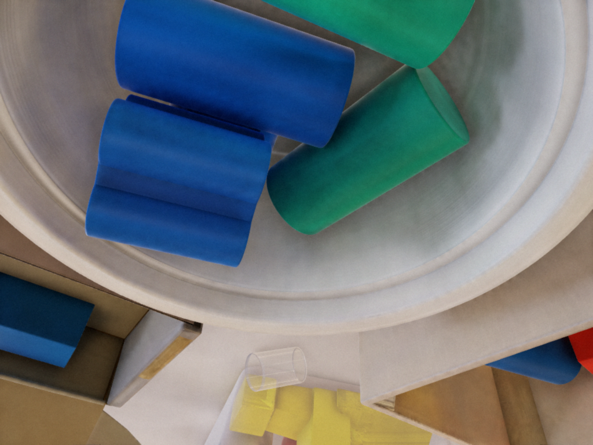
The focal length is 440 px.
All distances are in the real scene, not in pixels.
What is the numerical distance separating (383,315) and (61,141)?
11.2 cm

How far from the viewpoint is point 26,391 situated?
9.87 inches

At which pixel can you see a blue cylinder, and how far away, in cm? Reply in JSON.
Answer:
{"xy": [273, 70], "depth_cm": 11.3}

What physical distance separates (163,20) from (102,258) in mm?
74

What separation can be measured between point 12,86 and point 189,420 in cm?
37.1

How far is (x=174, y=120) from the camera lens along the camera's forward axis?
10.7 cm

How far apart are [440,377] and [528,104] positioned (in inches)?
4.25

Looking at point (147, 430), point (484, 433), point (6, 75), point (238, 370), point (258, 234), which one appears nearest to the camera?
point (6, 75)

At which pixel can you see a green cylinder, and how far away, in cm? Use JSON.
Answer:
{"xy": [375, 139], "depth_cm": 12.6}

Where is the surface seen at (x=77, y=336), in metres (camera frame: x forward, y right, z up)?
(0.248, -0.122, -0.064)

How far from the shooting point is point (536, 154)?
4.27 inches

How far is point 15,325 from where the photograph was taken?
234 mm

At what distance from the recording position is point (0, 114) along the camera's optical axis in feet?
0.356

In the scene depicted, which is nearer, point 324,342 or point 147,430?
point 324,342

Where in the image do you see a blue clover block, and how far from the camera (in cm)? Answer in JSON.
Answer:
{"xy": [208, 166], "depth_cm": 10.6}

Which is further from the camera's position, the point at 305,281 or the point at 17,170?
the point at 305,281

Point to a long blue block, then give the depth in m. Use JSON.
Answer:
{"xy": [25, 323], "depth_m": 0.237}

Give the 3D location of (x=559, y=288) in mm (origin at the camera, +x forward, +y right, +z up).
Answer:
(148, 88, -22)

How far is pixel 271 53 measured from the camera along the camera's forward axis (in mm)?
113

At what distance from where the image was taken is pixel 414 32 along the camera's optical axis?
0.101 meters

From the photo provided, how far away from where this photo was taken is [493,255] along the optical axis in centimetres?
12.5
